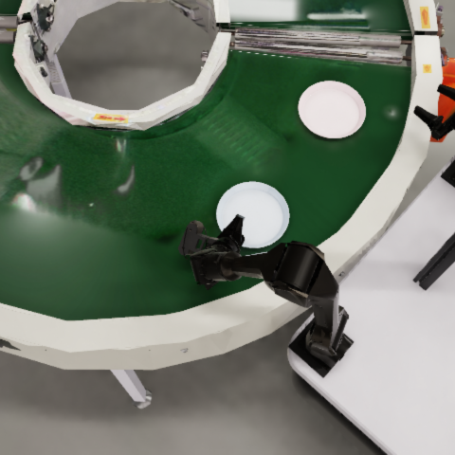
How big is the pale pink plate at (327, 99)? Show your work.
Physical size ~ 17.8 cm
Opposite edges: (298, 109), (365, 109)
Apparent size = 365 - 298 = 67 px
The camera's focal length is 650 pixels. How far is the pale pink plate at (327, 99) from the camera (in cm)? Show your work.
Depth = focal length * physical size / apparent size = 650 * 17.8 / 67 = 172.7 cm
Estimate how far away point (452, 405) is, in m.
1.469
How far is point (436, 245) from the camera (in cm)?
161.7
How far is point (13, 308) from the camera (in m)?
1.486
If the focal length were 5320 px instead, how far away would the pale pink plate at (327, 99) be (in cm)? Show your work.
Depth = focal length * physical size / apparent size = 5320 * 17.8 / 67 = 1413.4 cm
